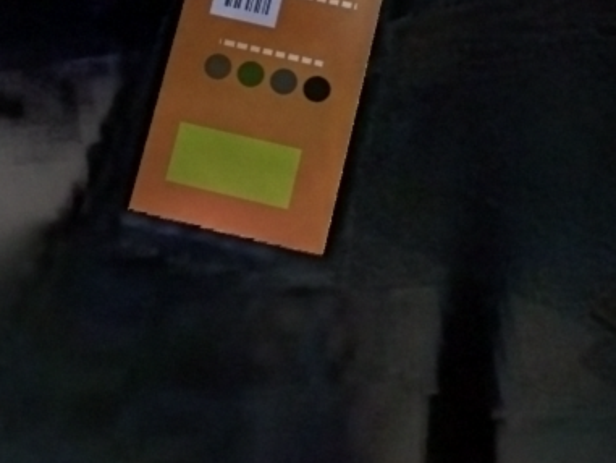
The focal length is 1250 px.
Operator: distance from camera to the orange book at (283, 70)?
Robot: 85.0 centimetres
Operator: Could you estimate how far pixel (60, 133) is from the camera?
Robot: 84.3 centimetres
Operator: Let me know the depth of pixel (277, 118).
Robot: 84.2 centimetres
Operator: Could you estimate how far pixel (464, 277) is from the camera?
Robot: 82.7 centimetres
